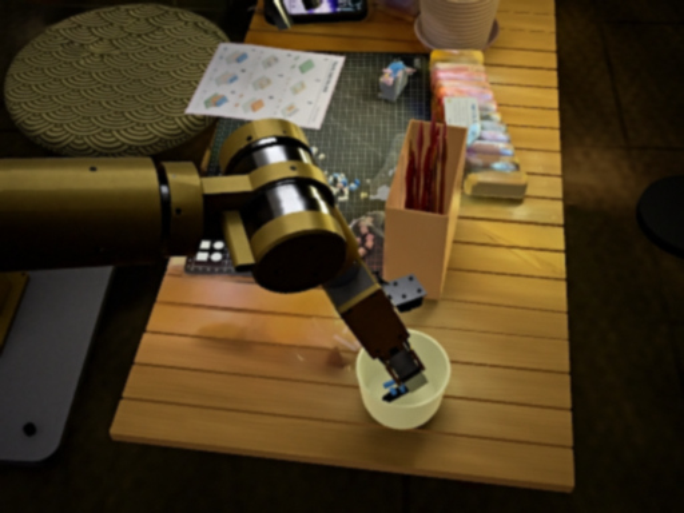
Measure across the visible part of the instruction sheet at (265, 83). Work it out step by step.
Real size ≈ 19.8 cm
Edge pixels: (203, 76), (332, 92)
Size in pixels = sqrt((332 - 203)^2 + (92 - 76)^2) = 130 px
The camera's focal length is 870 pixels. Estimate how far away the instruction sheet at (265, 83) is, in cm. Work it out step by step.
Distance = focal length * real size / size in pixels = 870 * 19.8 / 130 = 132.5 cm
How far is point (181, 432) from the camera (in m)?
0.915
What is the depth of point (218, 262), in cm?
106.1
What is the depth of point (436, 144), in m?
0.930
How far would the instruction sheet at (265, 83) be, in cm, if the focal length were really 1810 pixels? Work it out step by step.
Distance = focal length * real size / size in pixels = 1810 * 19.8 / 130 = 275.7 cm
